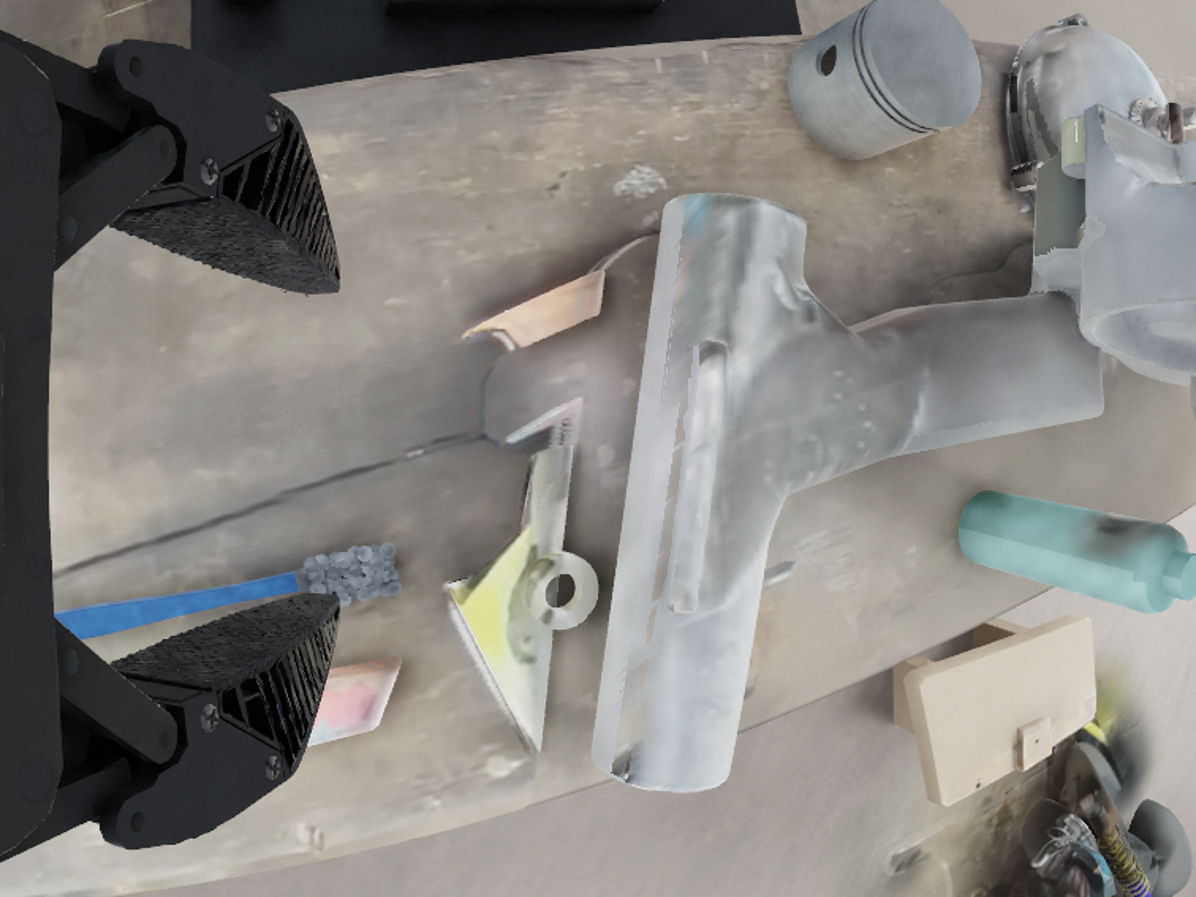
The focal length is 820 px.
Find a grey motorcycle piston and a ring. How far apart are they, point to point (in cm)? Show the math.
Grey motorcycle piston: pixel (908, 71), depth: about 26.0 cm
Ring: pixel (543, 616), depth: about 28.4 cm
Offset across the image: about 23.7 cm
Depth offset = 28.4 - 26.0 = 2.4 cm
Straight-line distance = sqrt(offset across the image^2 + depth offset^2) = sqrt(23.7^2 + 2.4^2) = 23.8 cm
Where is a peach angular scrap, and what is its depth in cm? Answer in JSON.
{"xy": [545, 307], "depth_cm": 28.2}
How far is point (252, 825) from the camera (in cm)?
26.1
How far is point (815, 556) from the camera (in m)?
0.332
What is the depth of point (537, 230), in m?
0.282
